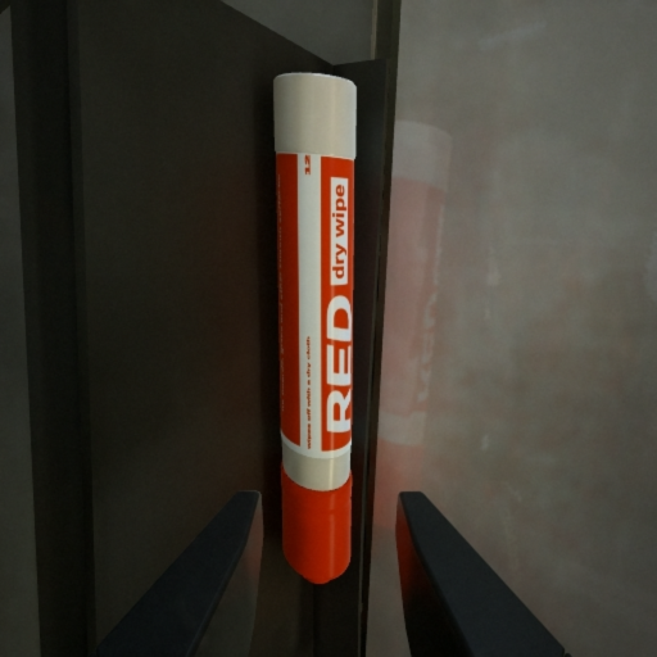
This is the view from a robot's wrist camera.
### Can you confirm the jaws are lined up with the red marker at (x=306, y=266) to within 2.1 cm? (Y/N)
N

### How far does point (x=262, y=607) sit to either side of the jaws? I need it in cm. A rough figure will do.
left: 2 cm

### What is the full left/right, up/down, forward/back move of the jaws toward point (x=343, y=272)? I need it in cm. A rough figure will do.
right: 0 cm; up: 3 cm; forward: 4 cm

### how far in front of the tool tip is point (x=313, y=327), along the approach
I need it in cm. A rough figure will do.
about 3 cm

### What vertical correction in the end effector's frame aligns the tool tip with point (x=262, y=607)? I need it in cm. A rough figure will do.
down: 6 cm

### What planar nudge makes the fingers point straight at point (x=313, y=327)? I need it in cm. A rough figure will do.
left: 0 cm; up: 2 cm

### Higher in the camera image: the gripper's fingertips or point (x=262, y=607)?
the gripper's fingertips

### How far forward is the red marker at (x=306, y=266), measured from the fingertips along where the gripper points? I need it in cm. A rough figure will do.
about 4 cm

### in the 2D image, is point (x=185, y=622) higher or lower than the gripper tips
lower

